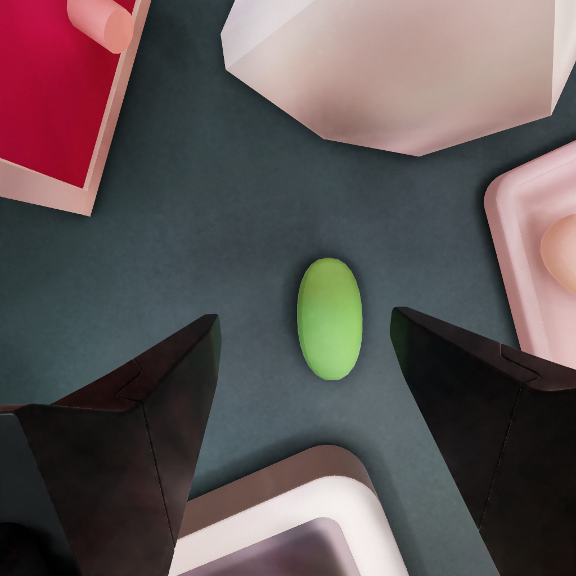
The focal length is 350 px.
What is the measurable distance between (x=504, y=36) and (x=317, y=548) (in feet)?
0.70

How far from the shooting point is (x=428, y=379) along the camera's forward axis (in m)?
0.09

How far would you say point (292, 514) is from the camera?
0.17 metres

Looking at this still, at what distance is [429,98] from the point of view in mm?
130

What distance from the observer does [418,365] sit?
9.2 centimetres

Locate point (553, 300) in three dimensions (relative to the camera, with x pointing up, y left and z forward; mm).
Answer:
(-7, -141, 187)

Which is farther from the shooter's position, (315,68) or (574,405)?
(315,68)

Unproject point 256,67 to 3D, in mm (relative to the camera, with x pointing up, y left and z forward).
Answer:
(104, 15, 166)

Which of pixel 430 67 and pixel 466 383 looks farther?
pixel 430 67

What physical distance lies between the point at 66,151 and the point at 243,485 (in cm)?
18.5

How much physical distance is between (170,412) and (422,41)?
125mm

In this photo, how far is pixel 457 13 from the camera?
0.10 m

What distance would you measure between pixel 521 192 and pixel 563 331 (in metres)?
0.08

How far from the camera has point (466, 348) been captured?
0.244ft

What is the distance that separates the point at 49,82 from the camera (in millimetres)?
135

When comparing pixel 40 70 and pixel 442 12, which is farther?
pixel 40 70

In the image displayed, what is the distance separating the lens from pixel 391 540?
0.17 m
